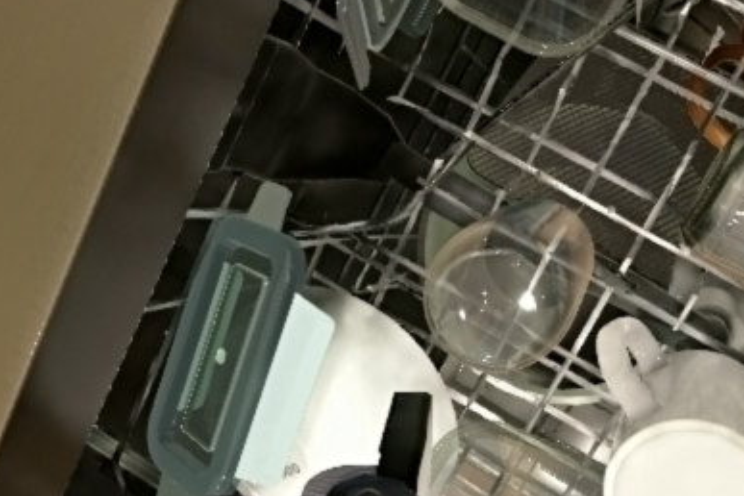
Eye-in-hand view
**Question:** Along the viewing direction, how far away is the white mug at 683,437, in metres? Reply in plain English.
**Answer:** From the viewpoint of this photo, the white mug at 683,437 is 0.362 m away.

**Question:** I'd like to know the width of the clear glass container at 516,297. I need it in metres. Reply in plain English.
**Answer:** The physical width of the clear glass container at 516,297 comes out to 0.068 m.

